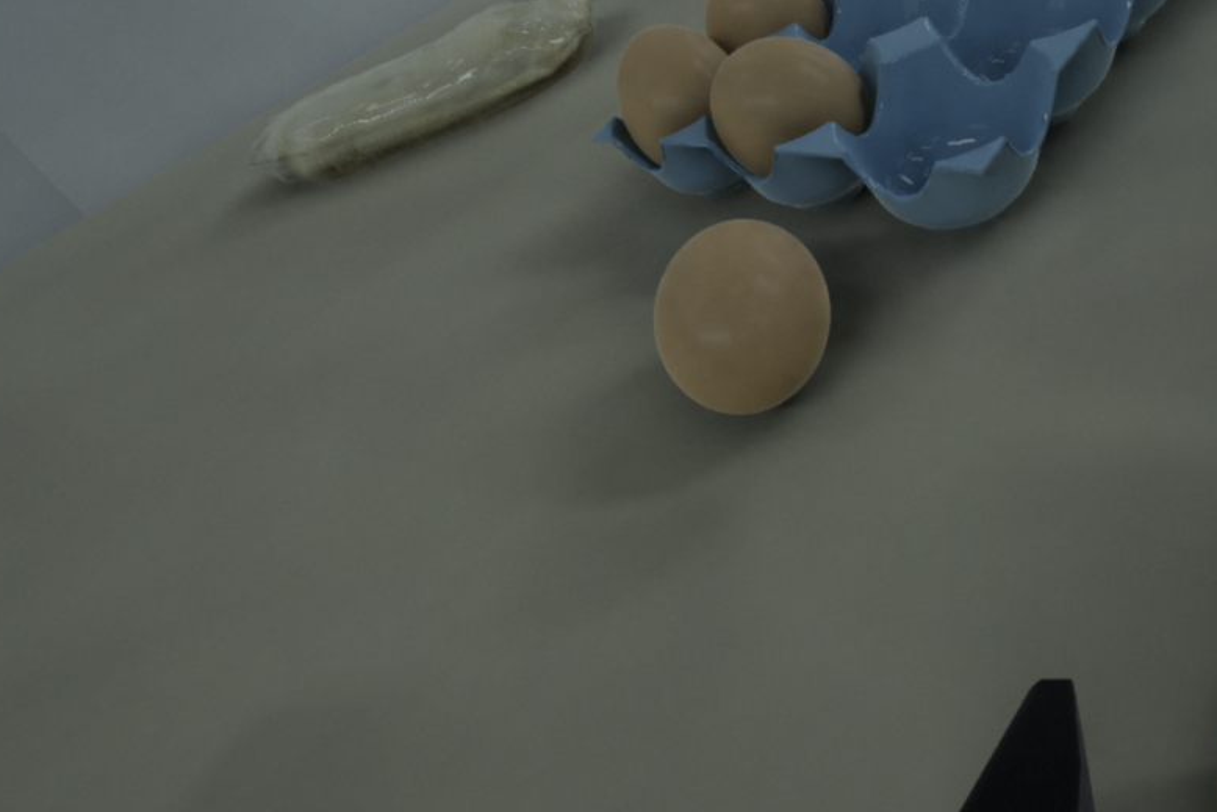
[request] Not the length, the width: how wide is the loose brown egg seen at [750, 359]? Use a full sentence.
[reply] The real-world width of the loose brown egg seen at [750, 359] is close to 39 millimetres.
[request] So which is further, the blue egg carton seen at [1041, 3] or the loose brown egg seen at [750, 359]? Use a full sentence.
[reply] Of the blue egg carton seen at [1041, 3] and the loose brown egg seen at [750, 359], the camera is farther from the blue egg carton.
